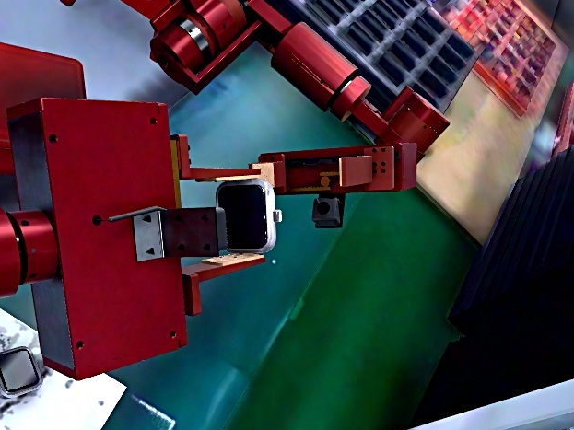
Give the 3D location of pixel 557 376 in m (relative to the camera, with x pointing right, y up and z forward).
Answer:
(0.327, -0.198, 0.679)

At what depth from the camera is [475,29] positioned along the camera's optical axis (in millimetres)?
1655

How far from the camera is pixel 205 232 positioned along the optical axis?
30.1 cm

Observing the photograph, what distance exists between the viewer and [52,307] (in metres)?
0.28

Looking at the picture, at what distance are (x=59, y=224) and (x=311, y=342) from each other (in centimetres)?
61.5

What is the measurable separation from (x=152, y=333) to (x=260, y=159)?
11.26 inches

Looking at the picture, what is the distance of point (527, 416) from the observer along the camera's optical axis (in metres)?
0.21

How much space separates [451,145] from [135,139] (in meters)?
1.12

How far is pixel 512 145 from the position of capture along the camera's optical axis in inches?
58.67

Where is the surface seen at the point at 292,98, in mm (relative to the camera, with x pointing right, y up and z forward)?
(6, 218, 1117)

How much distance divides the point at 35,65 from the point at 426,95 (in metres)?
0.83

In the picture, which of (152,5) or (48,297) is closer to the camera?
(48,297)

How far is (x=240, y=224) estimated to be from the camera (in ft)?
1.27

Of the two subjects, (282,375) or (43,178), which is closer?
(43,178)

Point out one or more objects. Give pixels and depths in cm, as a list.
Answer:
- red grid tray (487,29): 170.8 cm

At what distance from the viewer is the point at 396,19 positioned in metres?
1.25

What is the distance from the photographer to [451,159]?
1299mm

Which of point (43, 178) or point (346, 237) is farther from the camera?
point (346, 237)
